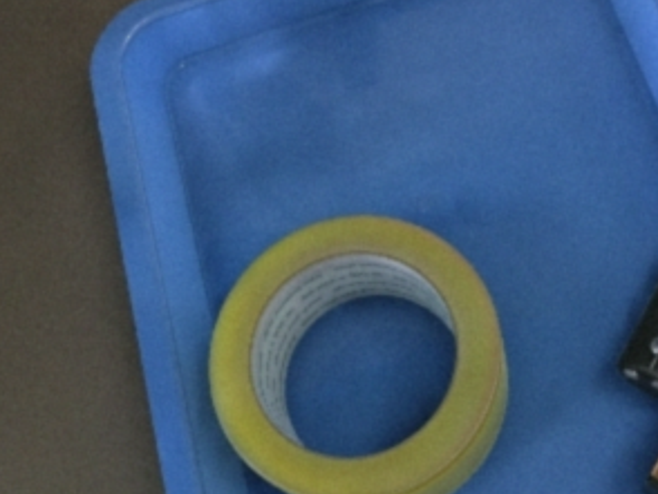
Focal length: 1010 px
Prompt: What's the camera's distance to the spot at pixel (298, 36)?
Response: 49.4 cm

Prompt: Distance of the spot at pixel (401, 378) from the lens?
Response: 42.3 cm

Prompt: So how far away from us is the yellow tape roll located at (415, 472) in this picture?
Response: 35.8 cm

